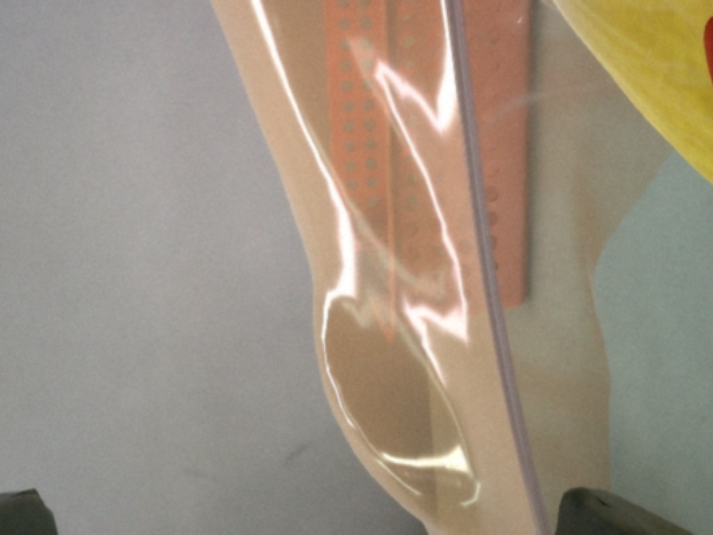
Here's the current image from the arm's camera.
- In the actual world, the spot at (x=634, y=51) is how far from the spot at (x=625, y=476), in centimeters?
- about 30.2 centimeters
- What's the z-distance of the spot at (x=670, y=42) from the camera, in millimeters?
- about 203 millimeters
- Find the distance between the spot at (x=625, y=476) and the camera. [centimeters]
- about 47.7 centimeters
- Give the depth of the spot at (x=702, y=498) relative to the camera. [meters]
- about 0.401 meters
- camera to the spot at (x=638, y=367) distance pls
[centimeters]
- about 44.9 centimeters
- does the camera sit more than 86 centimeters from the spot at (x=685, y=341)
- no
